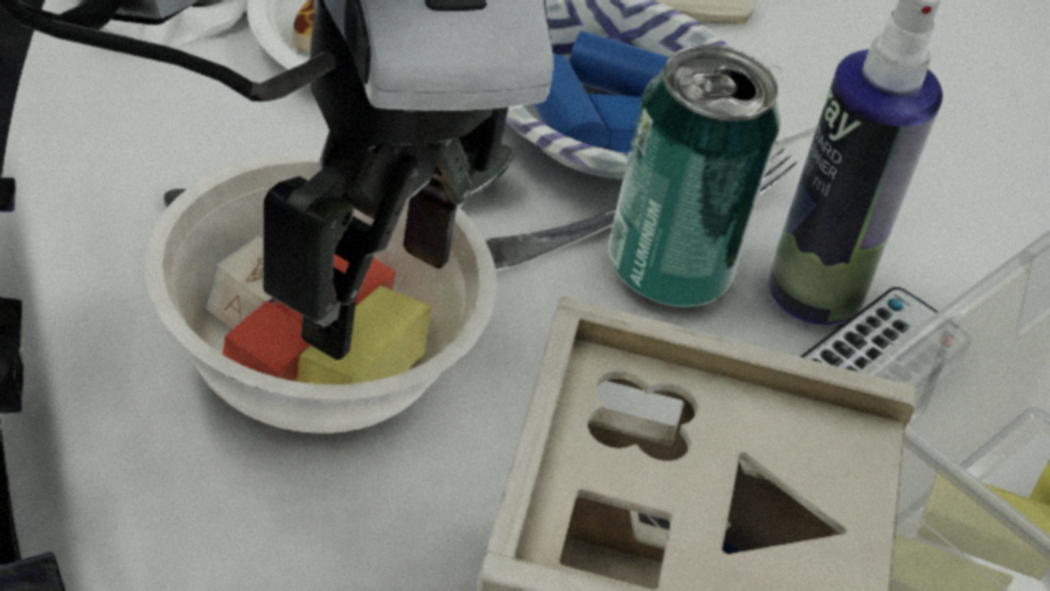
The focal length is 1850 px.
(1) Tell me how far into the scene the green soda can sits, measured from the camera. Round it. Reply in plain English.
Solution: The camera's distance to the green soda can comes out to 88 cm.
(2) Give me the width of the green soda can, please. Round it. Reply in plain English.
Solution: Measured across, the green soda can comes to 6 cm.
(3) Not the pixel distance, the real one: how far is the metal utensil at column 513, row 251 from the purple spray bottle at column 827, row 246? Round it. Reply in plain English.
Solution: The actual distance between the metal utensil at column 513, row 251 and the purple spray bottle at column 827, row 246 is close to 16 cm.
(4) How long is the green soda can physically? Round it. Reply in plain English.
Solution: End to end, the green soda can spans about 13 cm.
